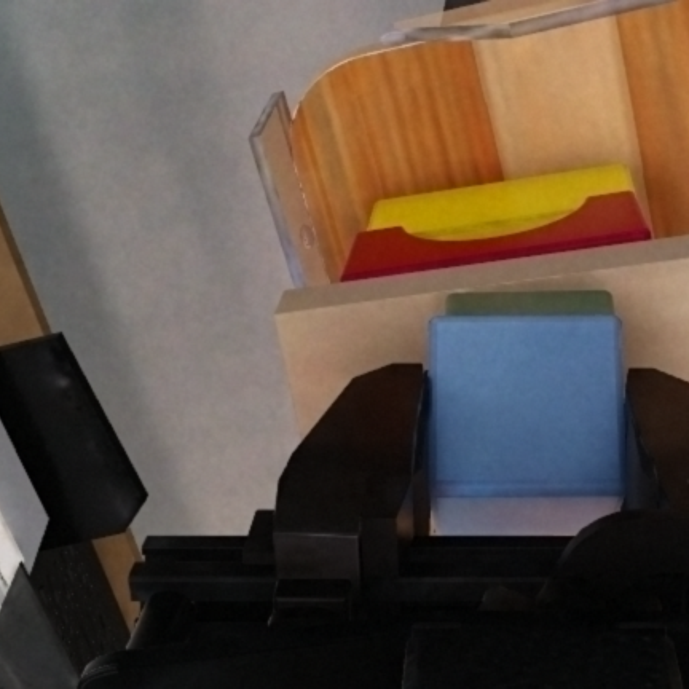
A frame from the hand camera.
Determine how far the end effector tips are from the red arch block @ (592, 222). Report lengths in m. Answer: 0.061 meters
